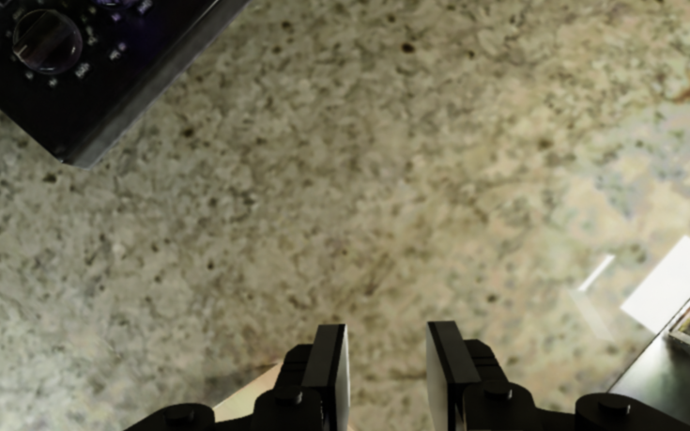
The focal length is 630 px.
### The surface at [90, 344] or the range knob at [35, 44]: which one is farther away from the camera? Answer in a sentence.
In this photo, of the surface at [90, 344] and the range knob at [35, 44], the more distant one is the surface at [90, 344].

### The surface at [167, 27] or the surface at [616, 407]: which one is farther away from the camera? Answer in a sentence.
In this photo, of the surface at [167, 27] and the surface at [616, 407], the more distant one is the surface at [167, 27].

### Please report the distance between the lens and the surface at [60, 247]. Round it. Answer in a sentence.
The surface at [60, 247] appears at a camera distance of 60 cm.

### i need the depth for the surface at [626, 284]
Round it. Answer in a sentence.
The surface at [626, 284] appears at a camera distance of 56 cm.

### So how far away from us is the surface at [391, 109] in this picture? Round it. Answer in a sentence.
The estimated depth of the surface at [391, 109] from the camera is 60 cm.

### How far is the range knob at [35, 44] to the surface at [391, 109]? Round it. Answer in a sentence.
distance from the range knob at [35, 44] to the surface at [391, 109] is roughly 30 cm

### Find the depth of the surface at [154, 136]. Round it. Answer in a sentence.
The surface at [154, 136] has a depth from the camera of 61 cm.

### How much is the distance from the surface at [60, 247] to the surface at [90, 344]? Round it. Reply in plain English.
Straight-line distance, the surface at [60, 247] to the surface at [90, 344]: 10 cm.

